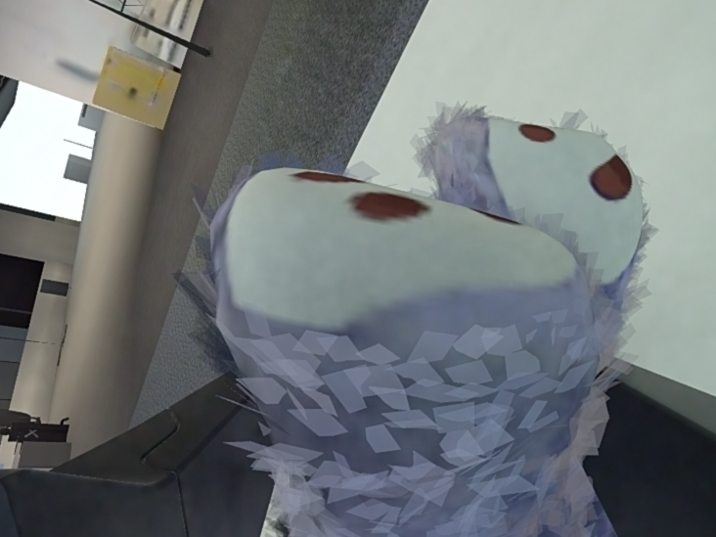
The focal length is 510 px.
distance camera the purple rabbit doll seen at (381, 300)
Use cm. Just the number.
6.1
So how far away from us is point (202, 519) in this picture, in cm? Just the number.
6.3
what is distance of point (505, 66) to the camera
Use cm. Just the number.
38.3
